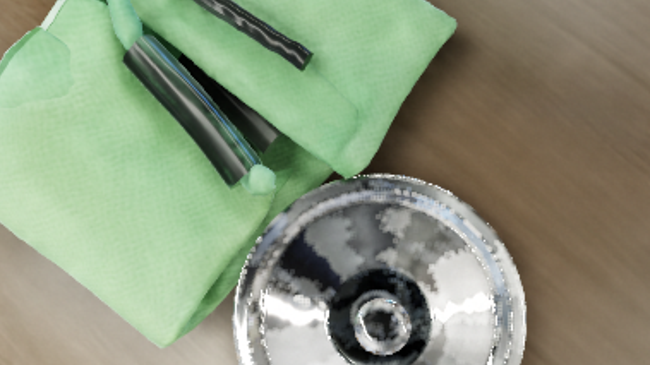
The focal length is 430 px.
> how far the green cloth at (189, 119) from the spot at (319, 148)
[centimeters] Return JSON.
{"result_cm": 4.0}
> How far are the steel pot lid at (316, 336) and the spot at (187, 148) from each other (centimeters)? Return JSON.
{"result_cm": 7.5}
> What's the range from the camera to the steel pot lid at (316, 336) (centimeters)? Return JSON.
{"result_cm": 14.0}
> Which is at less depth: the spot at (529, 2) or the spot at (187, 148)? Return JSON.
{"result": "spot at (187, 148)"}
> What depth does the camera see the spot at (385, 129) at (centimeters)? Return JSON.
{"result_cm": 13.7}
